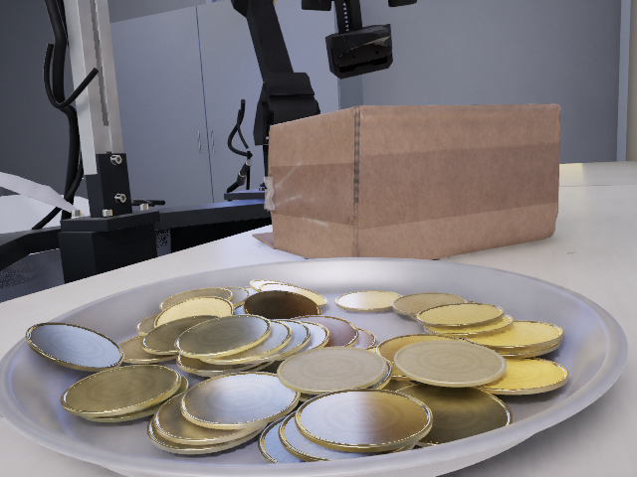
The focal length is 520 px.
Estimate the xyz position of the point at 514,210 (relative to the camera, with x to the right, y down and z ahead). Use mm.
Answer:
(147, -21, 390)

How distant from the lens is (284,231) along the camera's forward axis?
0.414 meters

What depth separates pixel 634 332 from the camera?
0.666 feet

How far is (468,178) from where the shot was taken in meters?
0.363

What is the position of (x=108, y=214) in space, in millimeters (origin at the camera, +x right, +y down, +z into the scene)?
(-197, -23, 489)

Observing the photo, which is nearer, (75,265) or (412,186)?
(412,186)

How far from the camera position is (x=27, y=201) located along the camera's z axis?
83.2 centimetres

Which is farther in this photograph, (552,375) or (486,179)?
(486,179)

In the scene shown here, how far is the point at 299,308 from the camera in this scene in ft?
0.741

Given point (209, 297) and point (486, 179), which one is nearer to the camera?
point (209, 297)

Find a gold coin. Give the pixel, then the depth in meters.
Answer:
[262,396], 0.147 meters

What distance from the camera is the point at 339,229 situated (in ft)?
1.111

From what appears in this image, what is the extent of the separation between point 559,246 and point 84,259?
41.1 centimetres

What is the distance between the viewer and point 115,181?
20.16 inches

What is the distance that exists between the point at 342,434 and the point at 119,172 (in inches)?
18.17

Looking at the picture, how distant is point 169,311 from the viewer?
8.89 inches

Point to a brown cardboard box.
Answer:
(343, 179)

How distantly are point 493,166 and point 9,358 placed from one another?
0.320 metres

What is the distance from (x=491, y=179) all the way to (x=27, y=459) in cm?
32.7
